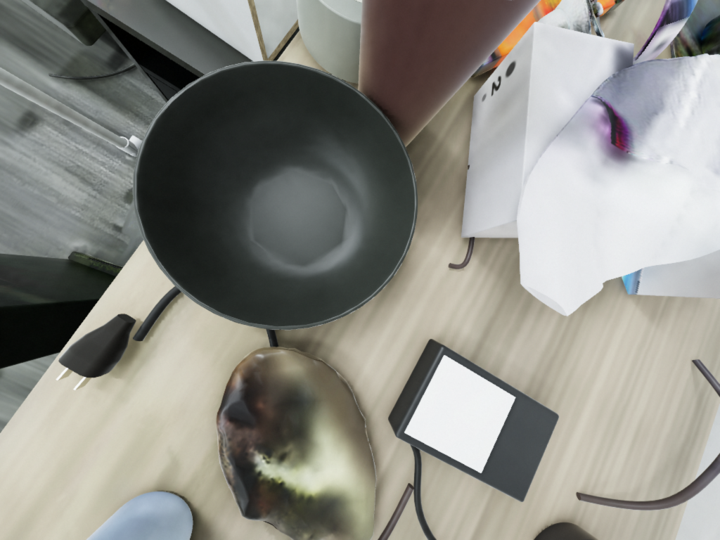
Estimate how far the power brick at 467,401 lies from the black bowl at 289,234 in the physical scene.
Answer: Somewhere around 8.3 inches.
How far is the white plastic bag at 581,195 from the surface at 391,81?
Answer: They're about 5.7 inches apart.
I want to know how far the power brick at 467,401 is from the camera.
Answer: The power brick at 467,401 sits about 7.4 inches away.
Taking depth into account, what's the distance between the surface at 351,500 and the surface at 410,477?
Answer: 2.4 inches
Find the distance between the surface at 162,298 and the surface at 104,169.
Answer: About 41.9 inches, straight-line.
